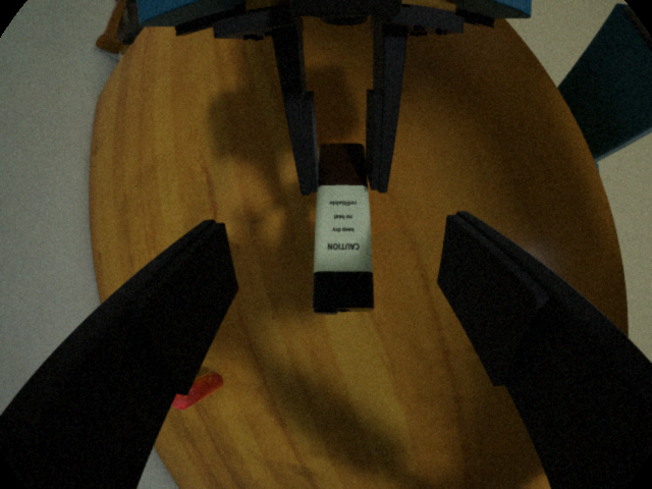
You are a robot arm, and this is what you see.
Of the lighter @ 343,183 and the spot at pixel 565,272, the manipulator's fingertips sit nearer to the lighter @ 343,183.
Centering the tool tip on the spot at pixel 592,283 calls for a sideways translation of 26.3 cm to the right.
Seen from the hand camera, aiming at the spot at pixel 343,270 calls for a shift down.
Looking down the gripper's axis, the fingertips are behind the spot at pixel 592,283 by 7.7 cm.
